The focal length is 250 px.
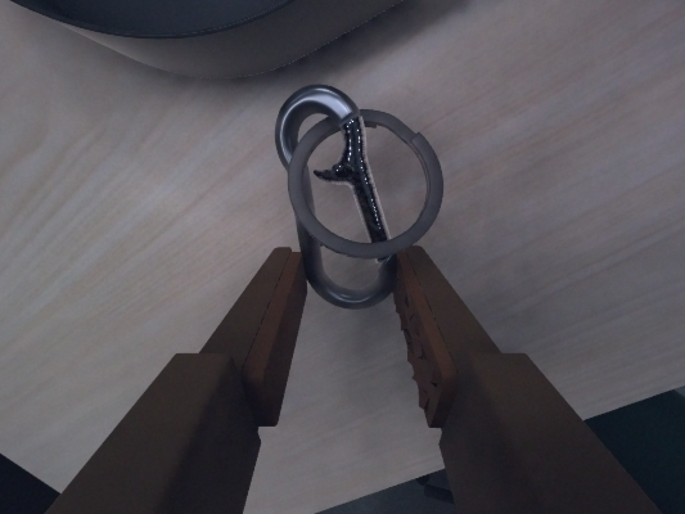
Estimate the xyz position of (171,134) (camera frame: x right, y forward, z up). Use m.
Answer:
(-0.062, 0.092, 0.045)

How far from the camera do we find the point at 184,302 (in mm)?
117

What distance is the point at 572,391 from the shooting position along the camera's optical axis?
0.12 m

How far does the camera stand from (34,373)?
137 mm

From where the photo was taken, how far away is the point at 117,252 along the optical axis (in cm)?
11.0

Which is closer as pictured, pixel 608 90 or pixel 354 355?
pixel 608 90

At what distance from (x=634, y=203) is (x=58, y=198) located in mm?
220

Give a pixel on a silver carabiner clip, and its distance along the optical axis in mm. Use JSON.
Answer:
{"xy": [354, 156], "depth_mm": 48}

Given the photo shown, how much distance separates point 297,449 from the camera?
5.75 inches

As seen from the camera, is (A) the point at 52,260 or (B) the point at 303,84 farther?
(A) the point at 52,260

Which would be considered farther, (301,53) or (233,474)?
(301,53)

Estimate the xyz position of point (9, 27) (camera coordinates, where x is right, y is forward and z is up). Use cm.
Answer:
(-10.9, 8.4, 7.6)

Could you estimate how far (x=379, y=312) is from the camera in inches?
4.44

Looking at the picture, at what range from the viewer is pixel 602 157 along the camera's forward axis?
0.09 m

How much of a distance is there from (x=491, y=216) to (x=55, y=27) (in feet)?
0.53

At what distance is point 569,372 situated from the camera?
118 mm

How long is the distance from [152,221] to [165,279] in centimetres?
2.6

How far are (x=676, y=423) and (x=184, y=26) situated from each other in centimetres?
57.2
